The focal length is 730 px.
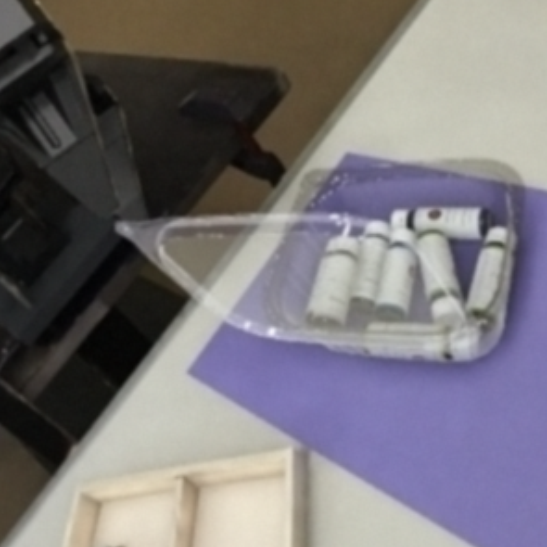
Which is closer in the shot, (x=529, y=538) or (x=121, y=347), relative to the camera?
(x=529, y=538)

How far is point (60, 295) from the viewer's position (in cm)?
67.7

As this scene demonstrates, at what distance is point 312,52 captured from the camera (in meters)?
2.161

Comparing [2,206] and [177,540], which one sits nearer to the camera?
[177,540]

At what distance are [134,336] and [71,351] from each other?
0.926 ft

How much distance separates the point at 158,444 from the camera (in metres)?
0.599

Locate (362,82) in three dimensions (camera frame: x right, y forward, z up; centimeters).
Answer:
(9.6, 76.8, 20.6)

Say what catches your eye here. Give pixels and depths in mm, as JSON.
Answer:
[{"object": "clear plastic box", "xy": [290, 282], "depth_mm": 413}, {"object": "small bottle", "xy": [475, 228], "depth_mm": 557}]

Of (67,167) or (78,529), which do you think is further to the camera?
(78,529)

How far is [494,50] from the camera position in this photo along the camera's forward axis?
0.699 m

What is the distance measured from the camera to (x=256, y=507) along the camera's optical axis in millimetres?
528

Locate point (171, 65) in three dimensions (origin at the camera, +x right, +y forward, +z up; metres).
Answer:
(-0.137, 0.939, 0.278)

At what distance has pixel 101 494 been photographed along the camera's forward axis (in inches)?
22.55

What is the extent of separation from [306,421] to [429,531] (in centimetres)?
11.5

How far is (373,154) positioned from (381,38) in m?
1.493

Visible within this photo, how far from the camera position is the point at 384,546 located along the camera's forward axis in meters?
0.478

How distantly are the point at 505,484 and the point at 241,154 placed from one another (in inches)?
18.06

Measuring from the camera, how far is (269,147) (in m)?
1.973
